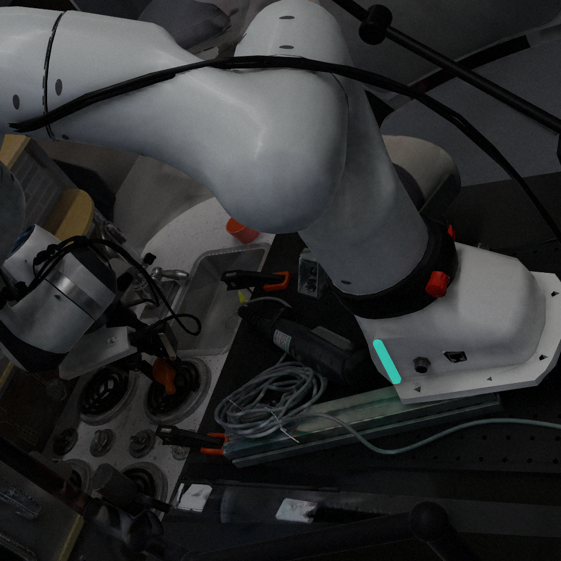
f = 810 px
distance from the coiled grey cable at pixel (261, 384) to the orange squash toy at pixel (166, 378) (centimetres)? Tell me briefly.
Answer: approx 32.6 cm
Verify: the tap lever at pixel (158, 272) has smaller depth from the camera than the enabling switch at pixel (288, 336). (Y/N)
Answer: N
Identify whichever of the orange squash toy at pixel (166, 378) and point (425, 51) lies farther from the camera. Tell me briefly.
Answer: The orange squash toy at pixel (166, 378) lies farther out.
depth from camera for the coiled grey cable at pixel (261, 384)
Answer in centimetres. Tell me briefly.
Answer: The camera is 104.8 cm from the coiled grey cable at pixel (261, 384).
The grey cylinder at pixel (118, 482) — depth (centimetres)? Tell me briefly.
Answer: Roughly 122.4 cm.
